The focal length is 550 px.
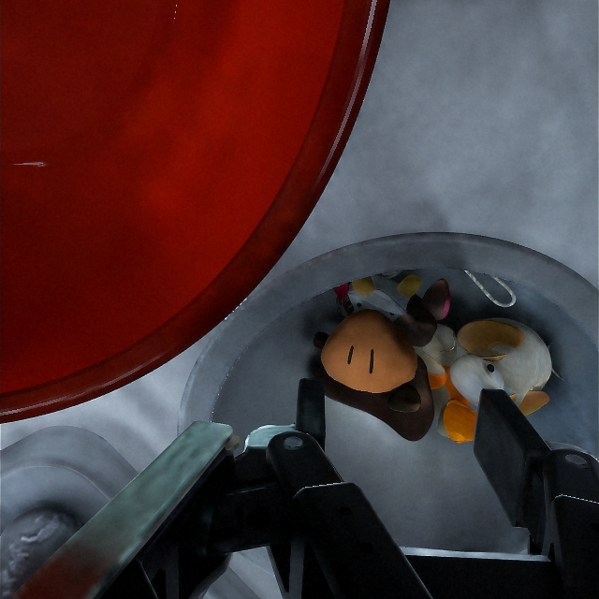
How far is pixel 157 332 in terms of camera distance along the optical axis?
0.293 ft

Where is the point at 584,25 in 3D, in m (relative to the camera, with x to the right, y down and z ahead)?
(0.072, -0.069, 0.139)

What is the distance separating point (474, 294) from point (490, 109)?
3.59 inches

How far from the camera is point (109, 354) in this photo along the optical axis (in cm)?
9.3

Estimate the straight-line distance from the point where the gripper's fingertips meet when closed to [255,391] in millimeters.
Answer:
81

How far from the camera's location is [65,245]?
0.118 m

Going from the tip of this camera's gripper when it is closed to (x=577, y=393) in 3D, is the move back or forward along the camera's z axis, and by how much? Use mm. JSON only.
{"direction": "forward", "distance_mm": 42}

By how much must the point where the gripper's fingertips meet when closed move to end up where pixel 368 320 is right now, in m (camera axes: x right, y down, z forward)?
(-0.005, -0.026, 0.032)

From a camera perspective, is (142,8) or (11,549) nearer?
(142,8)

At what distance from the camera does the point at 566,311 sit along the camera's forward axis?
0.173m

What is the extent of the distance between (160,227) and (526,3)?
107 millimetres

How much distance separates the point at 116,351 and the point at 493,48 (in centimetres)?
12.0

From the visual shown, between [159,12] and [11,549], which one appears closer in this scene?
[159,12]

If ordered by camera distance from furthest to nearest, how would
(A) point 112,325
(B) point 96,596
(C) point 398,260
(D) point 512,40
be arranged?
(C) point 398,260 → (D) point 512,40 → (A) point 112,325 → (B) point 96,596

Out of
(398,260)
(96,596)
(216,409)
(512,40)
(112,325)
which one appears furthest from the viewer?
(216,409)

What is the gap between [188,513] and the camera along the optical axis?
10.2cm

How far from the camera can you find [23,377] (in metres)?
0.097

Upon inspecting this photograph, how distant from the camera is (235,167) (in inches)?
3.81

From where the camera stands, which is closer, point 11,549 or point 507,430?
point 507,430

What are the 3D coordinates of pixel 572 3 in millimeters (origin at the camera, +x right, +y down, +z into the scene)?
(68, -74, 137)

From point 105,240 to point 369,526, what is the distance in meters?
0.076

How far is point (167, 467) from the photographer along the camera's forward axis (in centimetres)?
10.3

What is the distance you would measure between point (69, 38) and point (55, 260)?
4.7 cm

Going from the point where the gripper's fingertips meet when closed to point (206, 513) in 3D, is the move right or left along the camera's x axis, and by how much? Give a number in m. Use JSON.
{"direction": "left", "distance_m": 0.049}

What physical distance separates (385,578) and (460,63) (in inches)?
4.87

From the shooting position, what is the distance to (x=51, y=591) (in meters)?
0.074

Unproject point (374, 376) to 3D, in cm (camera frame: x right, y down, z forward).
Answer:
(2.8, 2.9, 20.5)
